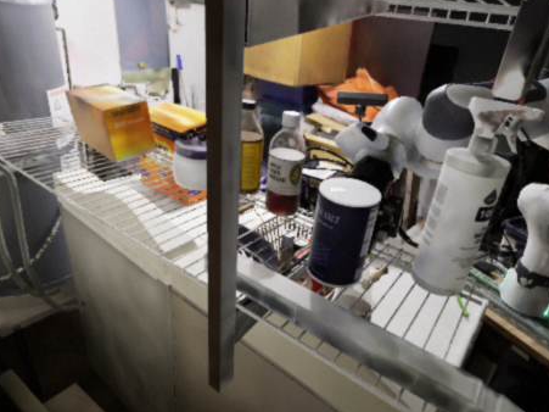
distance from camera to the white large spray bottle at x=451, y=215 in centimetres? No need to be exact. 48
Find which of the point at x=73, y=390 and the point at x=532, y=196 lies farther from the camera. point at x=73, y=390
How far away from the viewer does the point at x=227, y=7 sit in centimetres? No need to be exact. 30
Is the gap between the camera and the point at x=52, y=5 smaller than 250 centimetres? yes
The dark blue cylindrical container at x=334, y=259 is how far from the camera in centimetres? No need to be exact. 51
